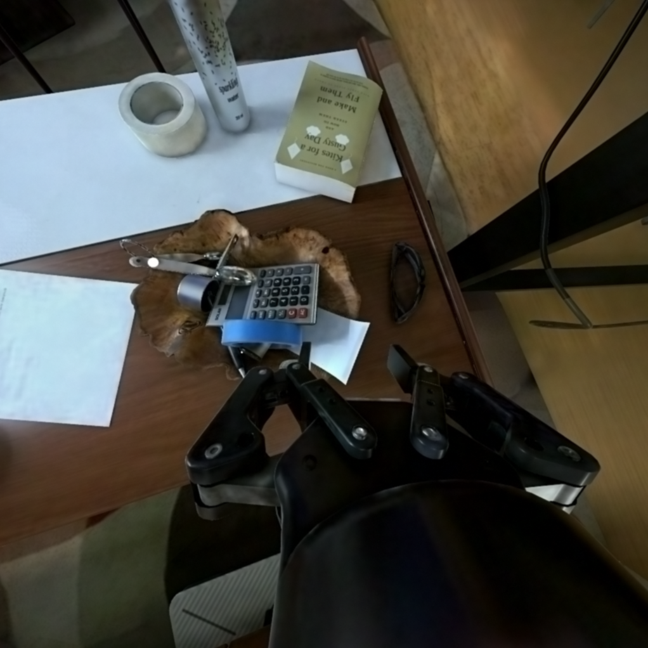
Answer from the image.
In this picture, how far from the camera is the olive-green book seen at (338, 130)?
32.3 cm.

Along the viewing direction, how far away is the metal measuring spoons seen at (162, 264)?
24.6 cm.

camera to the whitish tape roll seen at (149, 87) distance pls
31.4 cm.

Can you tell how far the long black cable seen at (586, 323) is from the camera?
24.6 cm.

